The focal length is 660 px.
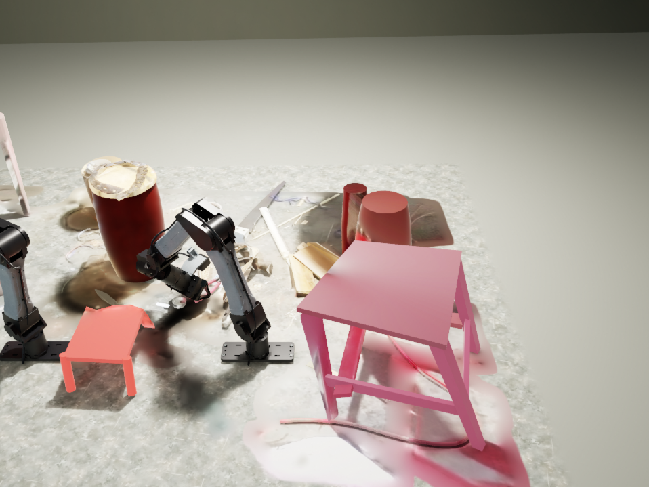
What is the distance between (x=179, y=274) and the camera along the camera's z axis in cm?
188.9

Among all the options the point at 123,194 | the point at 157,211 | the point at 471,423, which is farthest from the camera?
the point at 157,211

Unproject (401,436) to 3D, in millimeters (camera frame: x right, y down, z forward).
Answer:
(182, 458, 1572)

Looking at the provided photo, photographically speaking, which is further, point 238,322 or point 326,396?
point 238,322

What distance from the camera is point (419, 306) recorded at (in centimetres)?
150.1

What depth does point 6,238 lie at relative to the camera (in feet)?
5.18

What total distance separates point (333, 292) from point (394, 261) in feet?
0.65

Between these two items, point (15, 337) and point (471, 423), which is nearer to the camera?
point (471, 423)

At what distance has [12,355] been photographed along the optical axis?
1805 millimetres

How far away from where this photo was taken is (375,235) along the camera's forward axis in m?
1.88

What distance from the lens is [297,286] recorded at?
6.659 feet

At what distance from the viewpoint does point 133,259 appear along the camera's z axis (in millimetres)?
2020

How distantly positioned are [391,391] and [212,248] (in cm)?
56.0

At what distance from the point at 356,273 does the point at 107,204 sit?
799 millimetres

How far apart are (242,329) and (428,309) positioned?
511 millimetres

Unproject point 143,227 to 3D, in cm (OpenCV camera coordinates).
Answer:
(-54.4, -4.9, 197.3)

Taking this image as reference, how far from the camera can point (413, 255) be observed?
1665 mm
